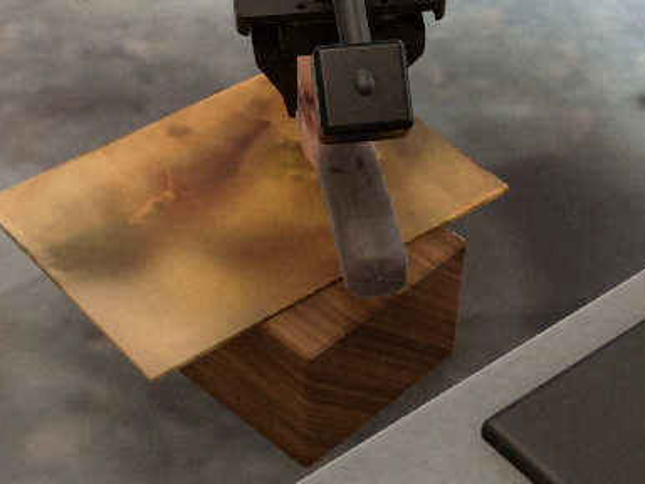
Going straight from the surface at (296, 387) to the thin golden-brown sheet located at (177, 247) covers 4in.
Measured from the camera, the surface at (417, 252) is 30in away.
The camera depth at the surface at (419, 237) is 31in.
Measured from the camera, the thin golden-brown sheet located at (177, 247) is 30in away.
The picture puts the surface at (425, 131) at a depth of 33in.
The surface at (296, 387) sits 29in from the camera.
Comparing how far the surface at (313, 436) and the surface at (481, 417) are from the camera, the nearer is the surface at (481, 417).
